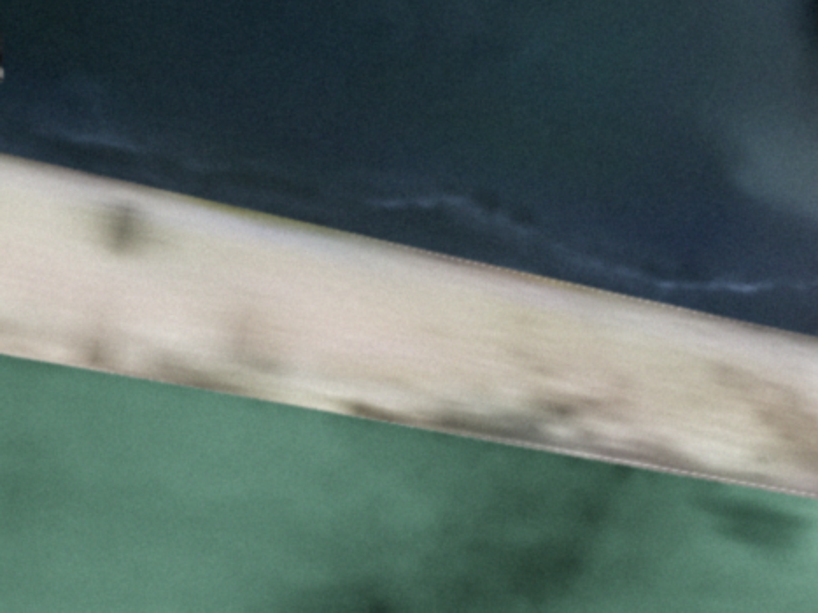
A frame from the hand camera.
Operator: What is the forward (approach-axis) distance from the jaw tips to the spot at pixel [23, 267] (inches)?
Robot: 3.4
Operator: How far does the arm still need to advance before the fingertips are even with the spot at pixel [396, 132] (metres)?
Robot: 0.126
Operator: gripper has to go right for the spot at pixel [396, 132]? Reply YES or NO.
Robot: YES
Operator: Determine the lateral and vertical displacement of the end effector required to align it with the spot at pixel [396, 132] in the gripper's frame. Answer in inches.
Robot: 1.5 to the right / 2.6 up
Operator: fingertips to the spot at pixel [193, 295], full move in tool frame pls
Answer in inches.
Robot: 0.2 to the left / 0.9 up / 4.0 forward
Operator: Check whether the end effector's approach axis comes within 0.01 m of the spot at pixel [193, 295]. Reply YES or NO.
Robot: NO
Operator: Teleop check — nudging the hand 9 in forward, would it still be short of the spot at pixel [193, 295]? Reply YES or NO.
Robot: NO
